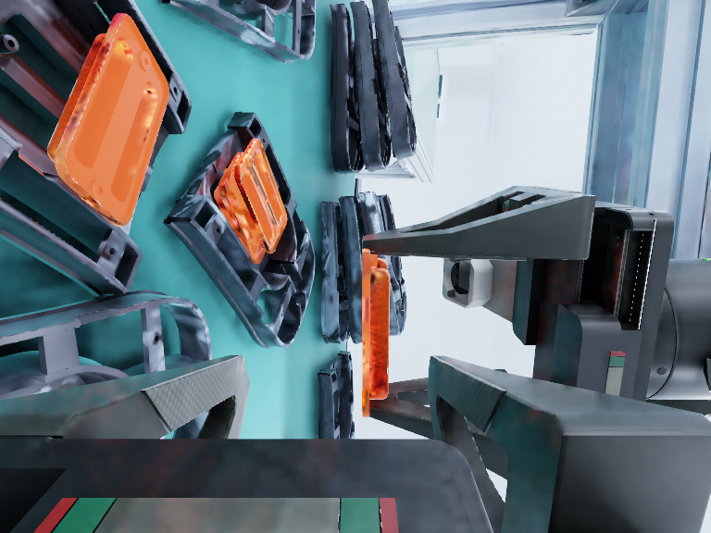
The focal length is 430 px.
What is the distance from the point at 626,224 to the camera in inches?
5.51

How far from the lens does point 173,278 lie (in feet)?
0.75

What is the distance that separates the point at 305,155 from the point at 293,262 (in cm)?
13.3

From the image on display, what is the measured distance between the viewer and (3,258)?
0.14 m

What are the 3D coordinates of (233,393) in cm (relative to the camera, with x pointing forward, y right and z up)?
(11.6, -3.3, -3.4)

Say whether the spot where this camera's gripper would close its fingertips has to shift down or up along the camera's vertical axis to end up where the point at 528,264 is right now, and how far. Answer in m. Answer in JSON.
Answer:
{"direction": "up", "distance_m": 0.035}

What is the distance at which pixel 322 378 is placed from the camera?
0.47 metres

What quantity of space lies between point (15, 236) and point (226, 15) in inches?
6.18

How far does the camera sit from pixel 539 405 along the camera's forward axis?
62 mm

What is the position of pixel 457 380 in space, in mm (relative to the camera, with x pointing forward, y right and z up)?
(97, 23, -26)

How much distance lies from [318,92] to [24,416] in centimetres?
41.8

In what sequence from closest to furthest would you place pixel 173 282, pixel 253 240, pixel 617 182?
pixel 173 282 < pixel 253 240 < pixel 617 182

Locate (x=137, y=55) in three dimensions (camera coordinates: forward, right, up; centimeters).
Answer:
(15.7, -8.0, 7.7)

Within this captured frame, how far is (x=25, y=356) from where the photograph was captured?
14.3cm

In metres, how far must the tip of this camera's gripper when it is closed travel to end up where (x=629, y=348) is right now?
0.10

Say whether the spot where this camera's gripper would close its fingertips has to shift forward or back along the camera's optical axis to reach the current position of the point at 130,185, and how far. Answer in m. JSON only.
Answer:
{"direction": "forward", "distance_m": 0.023}

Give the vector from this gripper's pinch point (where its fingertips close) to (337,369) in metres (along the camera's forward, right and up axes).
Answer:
(0.402, -0.017, -0.095)

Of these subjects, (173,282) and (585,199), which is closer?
(585,199)

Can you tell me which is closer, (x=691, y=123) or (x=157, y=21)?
(x=157, y=21)

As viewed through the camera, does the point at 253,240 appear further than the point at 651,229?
Yes

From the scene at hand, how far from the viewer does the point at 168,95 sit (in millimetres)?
177

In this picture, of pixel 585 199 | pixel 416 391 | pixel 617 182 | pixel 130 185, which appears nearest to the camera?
pixel 585 199

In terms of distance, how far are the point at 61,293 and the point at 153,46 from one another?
4.17 inches

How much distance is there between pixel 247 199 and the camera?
24.5 cm

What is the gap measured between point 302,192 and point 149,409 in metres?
0.34

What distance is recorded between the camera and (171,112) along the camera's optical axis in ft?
0.62
